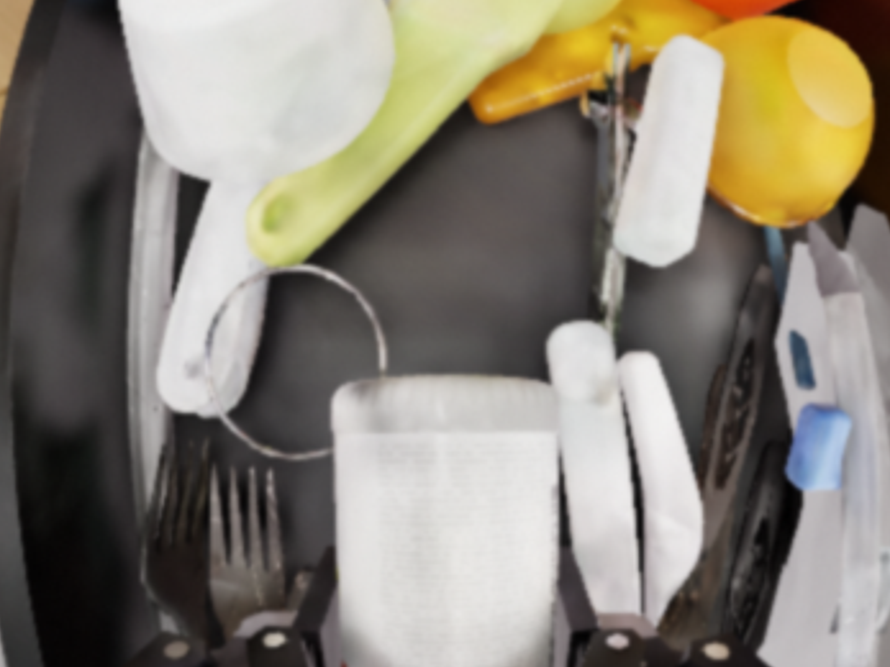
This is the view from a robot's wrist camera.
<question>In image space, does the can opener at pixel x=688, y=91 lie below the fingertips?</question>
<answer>No.</answer>
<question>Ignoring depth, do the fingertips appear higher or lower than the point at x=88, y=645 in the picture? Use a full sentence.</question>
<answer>The fingertips are higher in the picture.</answer>
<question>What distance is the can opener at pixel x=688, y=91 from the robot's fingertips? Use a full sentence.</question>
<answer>The gap between the jaw tips and the can opener is about 14.8 centimeters.</answer>
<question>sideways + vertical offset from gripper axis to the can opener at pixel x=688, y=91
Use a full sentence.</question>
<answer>To center the can opener at pixel x=688, y=91 on the tool axis, the gripper moves 6.6 centimeters to the right and 13.0 centimeters up.</answer>
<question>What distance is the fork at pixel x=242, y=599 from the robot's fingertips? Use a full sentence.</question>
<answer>The gap between the jaw tips and the fork at pixel x=242, y=599 is about 7.0 centimeters.</answer>
